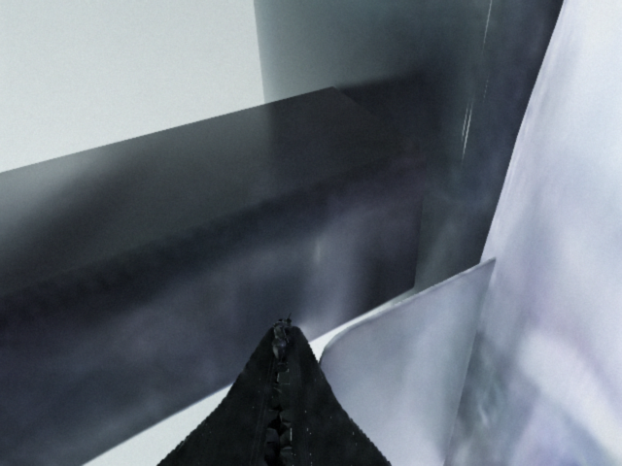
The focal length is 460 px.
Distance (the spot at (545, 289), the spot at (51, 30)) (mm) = 1078
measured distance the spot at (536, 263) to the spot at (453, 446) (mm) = 81
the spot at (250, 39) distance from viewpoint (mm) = 965
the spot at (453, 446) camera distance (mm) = 140
